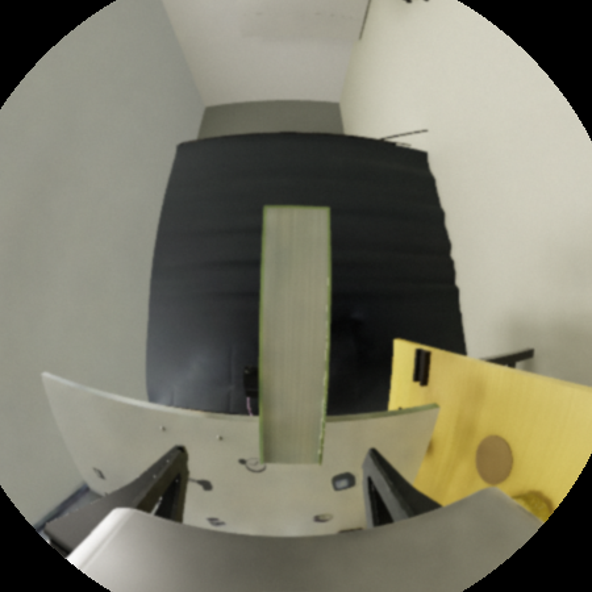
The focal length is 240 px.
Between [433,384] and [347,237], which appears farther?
[347,237]

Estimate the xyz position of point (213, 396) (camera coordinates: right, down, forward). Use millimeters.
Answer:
(-467, 577, 1211)

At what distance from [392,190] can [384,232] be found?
35.4cm

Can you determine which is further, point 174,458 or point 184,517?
point 184,517

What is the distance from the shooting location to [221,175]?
1.41 metres

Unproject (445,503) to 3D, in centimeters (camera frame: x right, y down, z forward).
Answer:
(36.2, 48.8, 32.4)

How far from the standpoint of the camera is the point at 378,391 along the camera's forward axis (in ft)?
3.90

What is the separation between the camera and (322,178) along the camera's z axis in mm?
1431

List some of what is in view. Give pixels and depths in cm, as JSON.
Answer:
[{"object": "brown round coaster", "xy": [487, 458], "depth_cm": 26.1}, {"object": "light green book", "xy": [309, 275], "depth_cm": 13.9}]

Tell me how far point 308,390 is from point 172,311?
1363mm

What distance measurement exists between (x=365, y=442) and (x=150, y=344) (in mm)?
1378

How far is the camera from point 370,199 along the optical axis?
1.40m

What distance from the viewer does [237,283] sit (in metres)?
1.31

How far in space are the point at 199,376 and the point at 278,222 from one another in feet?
4.36

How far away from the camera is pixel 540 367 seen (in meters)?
0.62

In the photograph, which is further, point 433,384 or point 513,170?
point 513,170

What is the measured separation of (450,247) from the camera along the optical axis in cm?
137.2

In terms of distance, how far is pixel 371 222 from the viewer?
1372 mm
